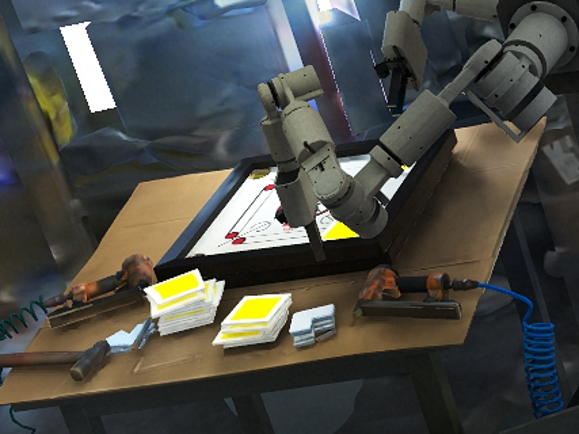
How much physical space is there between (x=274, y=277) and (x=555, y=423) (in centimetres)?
64.6

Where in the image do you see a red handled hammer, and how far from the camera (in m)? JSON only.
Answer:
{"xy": [37, 358], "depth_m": 4.293}

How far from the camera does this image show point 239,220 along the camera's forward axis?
4.536 meters

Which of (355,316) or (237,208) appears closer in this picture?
(355,316)

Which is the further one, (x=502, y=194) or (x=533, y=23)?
(x=502, y=194)

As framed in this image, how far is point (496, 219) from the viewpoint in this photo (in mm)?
4272

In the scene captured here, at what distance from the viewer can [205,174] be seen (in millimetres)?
4972

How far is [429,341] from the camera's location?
3920 millimetres

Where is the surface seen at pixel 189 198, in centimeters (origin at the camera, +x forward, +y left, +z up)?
(486.4, 21.8, 4.0)

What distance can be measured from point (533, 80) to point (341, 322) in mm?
607

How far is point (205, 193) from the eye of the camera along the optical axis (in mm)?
4865

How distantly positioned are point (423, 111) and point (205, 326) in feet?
2.338

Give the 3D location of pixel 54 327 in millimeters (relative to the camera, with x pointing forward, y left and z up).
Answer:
(4422, 464, -219)

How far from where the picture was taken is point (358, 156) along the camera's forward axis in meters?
4.647

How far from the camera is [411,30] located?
4.598 meters

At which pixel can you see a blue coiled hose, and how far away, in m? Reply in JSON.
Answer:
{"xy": [543, 341], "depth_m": 4.012}

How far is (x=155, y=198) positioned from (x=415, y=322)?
3.566 ft

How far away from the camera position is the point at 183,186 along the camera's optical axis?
4942 mm

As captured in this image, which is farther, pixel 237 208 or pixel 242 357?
pixel 237 208
